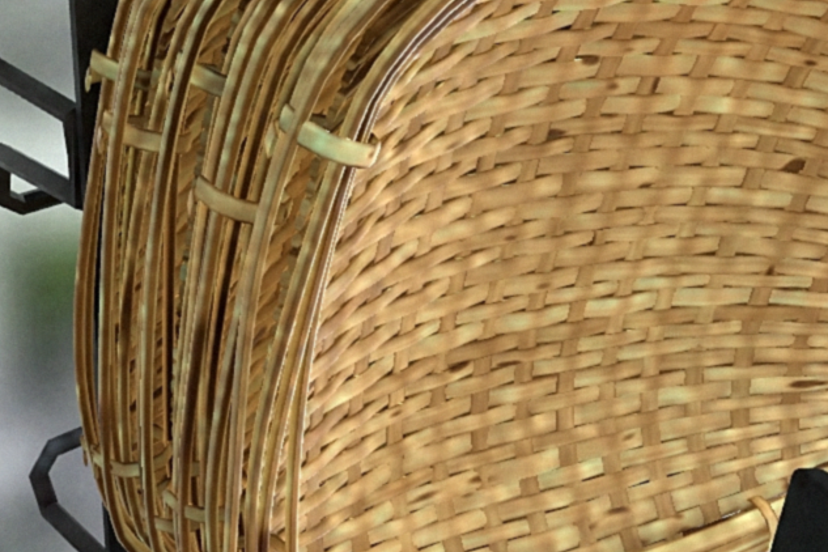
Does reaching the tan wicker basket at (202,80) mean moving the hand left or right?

left

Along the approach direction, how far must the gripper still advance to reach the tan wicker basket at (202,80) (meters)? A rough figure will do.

approx. 0.04m

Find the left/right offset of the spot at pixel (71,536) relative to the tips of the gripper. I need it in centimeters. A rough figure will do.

7cm to the left

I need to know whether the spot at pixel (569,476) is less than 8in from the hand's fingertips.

yes

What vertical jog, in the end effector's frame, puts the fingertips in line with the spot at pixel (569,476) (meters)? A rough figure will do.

0.07m down

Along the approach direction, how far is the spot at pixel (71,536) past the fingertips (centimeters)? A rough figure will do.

approx. 9cm

